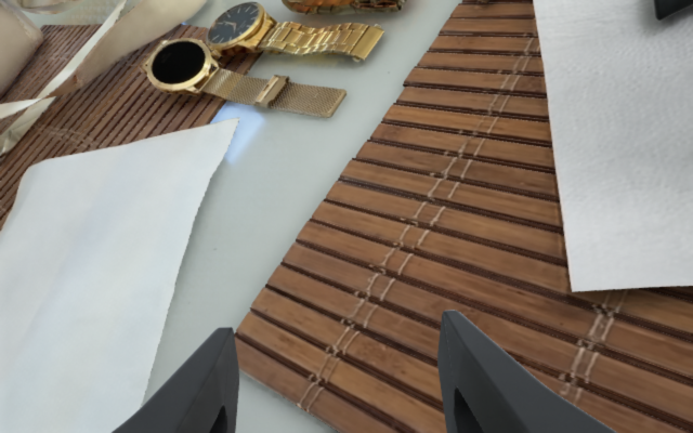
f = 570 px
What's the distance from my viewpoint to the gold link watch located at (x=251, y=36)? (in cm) approx. 36.9 centimeters
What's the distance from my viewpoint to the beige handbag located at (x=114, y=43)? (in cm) approx. 45.4 centimeters
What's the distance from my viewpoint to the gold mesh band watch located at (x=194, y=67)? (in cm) approx. 37.0 centimeters
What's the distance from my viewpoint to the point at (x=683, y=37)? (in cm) approx. 22.0 centimeters
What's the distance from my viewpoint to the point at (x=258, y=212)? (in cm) approx. 28.5 centimeters
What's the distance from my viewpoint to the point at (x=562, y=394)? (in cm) approx. 16.8 centimeters
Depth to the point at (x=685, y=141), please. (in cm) approx. 19.4 centimeters
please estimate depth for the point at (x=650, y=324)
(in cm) approx. 16.8 centimeters
